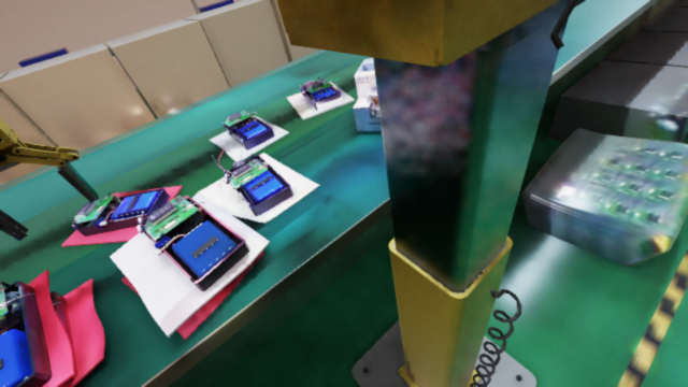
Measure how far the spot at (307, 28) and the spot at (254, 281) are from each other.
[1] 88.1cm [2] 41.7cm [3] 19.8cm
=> 2
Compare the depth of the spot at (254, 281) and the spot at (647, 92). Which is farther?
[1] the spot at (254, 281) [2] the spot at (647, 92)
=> 2
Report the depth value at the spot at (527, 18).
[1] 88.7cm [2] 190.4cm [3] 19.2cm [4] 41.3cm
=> 3
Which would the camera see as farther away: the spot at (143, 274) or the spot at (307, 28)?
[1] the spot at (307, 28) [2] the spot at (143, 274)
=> 2
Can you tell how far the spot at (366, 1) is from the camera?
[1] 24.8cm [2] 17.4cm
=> 2
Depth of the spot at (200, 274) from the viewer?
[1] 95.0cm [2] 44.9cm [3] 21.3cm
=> 2
